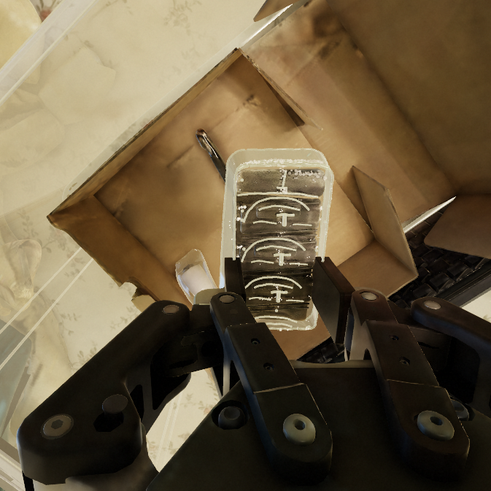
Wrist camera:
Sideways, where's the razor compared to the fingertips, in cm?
Left 2.5 centimetres.
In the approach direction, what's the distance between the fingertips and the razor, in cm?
26.2 centimetres.
